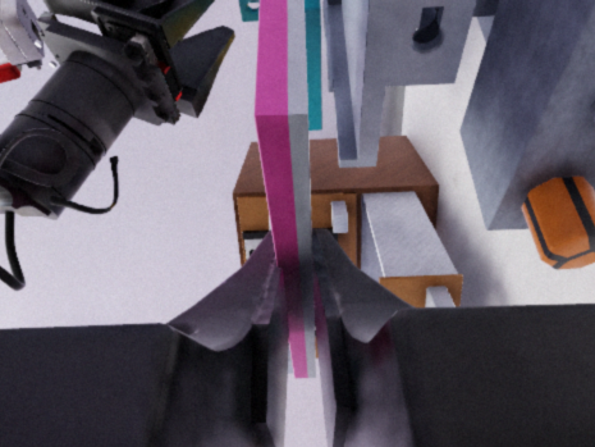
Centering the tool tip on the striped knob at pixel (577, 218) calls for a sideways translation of 9.9 centimeters to the right.
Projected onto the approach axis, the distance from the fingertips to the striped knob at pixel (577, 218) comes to 1.6 centimeters.
